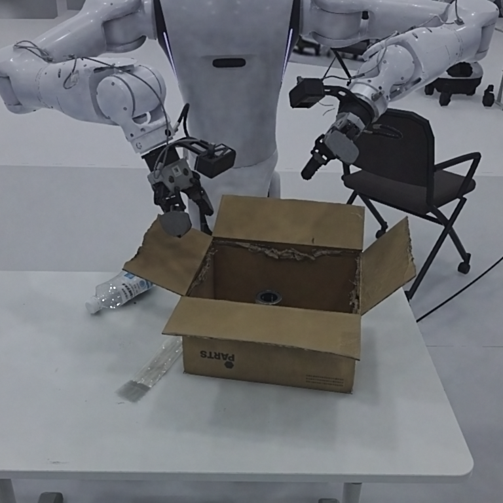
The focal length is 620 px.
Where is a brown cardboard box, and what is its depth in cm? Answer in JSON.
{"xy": [259, 234], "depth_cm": 125.2}
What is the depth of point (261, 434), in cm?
100.3
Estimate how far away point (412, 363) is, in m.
1.168
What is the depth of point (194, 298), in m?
1.050
